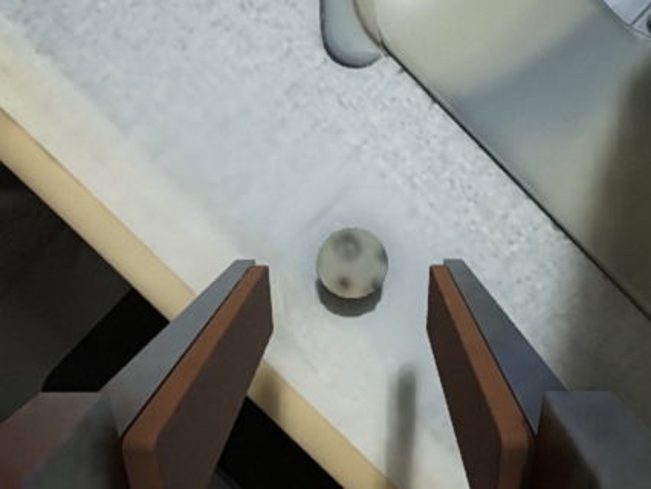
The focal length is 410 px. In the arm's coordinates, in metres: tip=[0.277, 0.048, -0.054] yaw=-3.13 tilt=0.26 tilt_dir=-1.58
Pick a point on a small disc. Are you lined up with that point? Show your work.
Small disc: pixel (355, 260)
Going straight down, the gripper lands at: (353, 278)
Offset right in the picture: about 0.000 m
Offset up in the picture: about 0.005 m
Picture right, in the arm's axes = (cos(yaw), sin(yaw)) = (cos(-3.13), sin(-3.13)) = (-1.000, -0.012)
Picture up, in the arm's axes = (-sin(yaw), cos(yaw)) = (0.012, -1.000)
Move = offset right * picture right + offset up * picture up = 0.000 * (-1.000, -0.012) + 0.005 * (0.012, -1.000) = (0.000, -0.005) m
Target = tip + move = (0.277, 0.048) + (0.000, -0.005) = (0.277, 0.043) m
Length of the move = sqrt(0.000^2 + (-0.005)^2) = 0.005 m
Lined up (within 0.02 m)? 0.005 < 0.02, so yes
